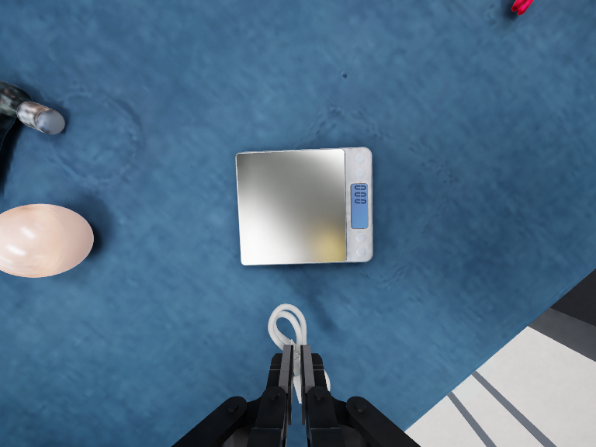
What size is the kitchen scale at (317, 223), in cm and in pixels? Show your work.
Physical size ≈ 12.0 cm
Edge pixels: (238, 209), (372, 204)
Size in pixels = sqrt((372 - 238)^2 + (209 - 204)^2) = 134 px
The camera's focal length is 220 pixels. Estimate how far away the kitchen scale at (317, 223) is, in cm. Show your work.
Distance from the camera = focal length * physical size / size in pixels = 220 * 12.0 / 134 = 19.7 cm
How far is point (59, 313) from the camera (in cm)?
22.4
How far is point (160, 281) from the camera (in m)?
0.22
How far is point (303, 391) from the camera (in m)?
0.11
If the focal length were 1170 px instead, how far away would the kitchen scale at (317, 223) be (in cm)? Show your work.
Distance from the camera = focal length * physical size / size in pixels = 1170 * 12.0 / 134 = 104.8 cm
